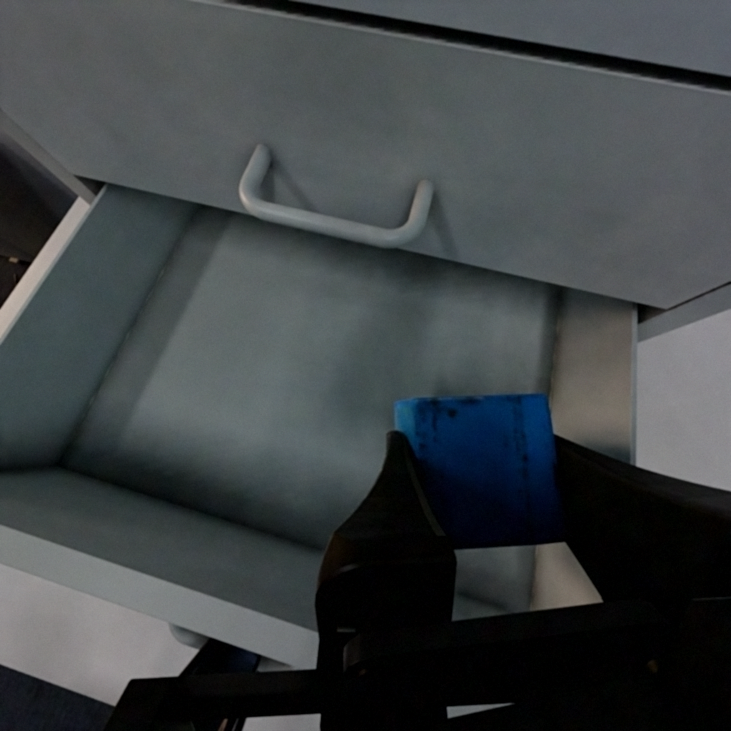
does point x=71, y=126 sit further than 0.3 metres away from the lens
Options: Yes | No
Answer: No
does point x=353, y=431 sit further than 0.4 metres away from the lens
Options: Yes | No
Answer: No
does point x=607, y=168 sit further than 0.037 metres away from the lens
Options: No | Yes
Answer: Yes
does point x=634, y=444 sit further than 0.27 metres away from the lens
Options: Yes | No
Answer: No
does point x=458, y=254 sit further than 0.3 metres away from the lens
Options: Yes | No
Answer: No
